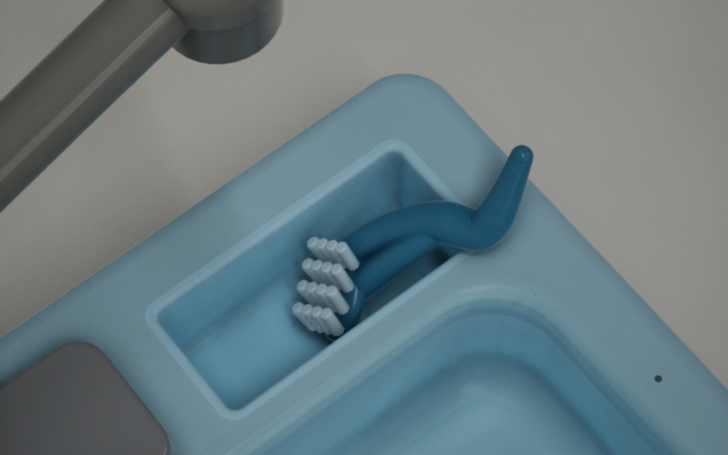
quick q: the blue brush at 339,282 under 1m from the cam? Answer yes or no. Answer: yes
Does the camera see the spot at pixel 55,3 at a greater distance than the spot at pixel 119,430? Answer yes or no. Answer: yes
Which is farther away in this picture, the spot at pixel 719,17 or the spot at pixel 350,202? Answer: the spot at pixel 719,17
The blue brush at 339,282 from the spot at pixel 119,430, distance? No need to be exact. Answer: 0.08m
